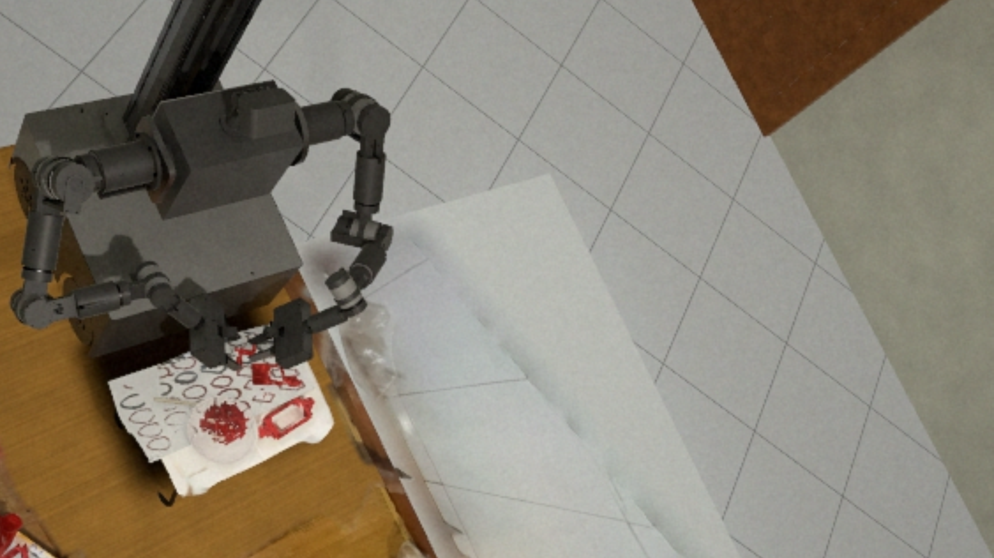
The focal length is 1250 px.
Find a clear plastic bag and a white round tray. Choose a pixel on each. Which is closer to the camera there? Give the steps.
Clear plastic bag: pixel (371, 371), depth ≈ 400.6 cm
White round tray: pixel (237, 449), depth ≈ 309.9 cm
Depths: 309.9 < 400.6
Answer: white round tray
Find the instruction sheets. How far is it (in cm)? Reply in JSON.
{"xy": [189, 375], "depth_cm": 311.4}
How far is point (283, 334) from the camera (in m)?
3.01
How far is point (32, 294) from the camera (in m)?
2.73
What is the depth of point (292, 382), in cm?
322.4
